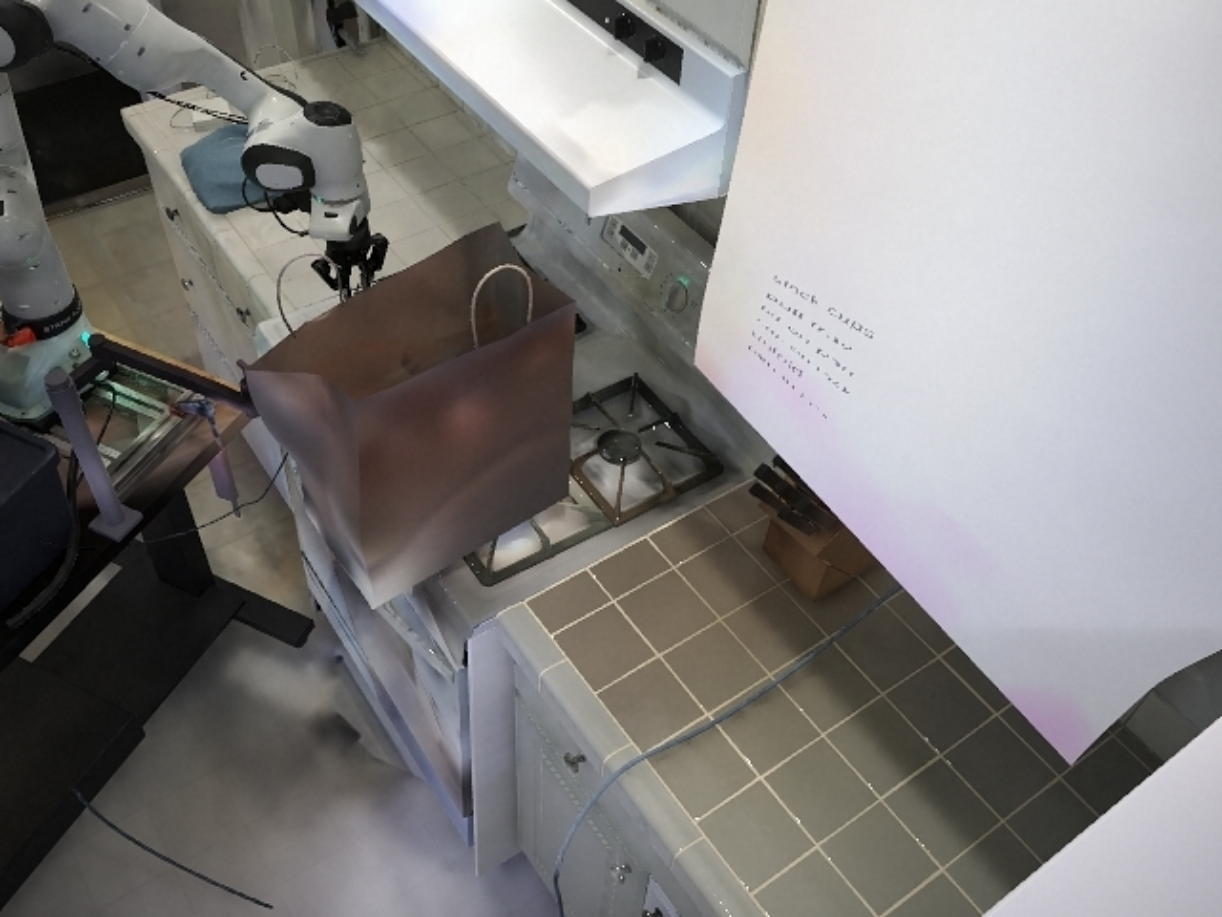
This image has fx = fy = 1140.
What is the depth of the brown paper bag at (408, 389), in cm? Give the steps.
Real size ≈ 44.0 cm
Opposite edges: (292, 457), (570, 296)
Size in the image = √((570 - 292)² + (457 - 296)²) = 321 px
Depth = focal length × real size / size in the image = 1140 × 44.0 / 321 = 156.3 cm
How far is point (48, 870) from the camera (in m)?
2.283
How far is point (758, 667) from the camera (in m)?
1.609
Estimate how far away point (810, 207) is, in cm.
115.6
